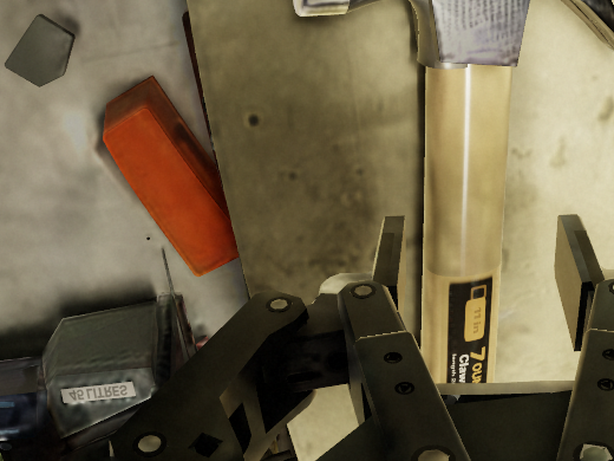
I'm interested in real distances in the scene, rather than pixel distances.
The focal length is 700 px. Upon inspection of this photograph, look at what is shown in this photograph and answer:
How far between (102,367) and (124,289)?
10.07 inches

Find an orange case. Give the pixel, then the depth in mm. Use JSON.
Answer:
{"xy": [148, 167], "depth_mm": 1089}

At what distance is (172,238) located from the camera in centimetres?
114.9

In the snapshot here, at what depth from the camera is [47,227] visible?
3.935 ft

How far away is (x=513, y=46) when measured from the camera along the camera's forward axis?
18.7 cm

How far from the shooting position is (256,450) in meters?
0.146

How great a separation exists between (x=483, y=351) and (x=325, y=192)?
0.258ft

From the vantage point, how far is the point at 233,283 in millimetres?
1298

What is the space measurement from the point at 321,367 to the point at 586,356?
0.060 metres

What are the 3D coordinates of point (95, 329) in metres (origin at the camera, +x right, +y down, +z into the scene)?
(-0.370, 0.177, 1.181)

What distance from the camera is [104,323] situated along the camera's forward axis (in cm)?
120.1

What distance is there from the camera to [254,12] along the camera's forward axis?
196 millimetres

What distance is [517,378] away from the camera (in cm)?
27.4

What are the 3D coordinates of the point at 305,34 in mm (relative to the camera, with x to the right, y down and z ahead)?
(-1, -57, 201)
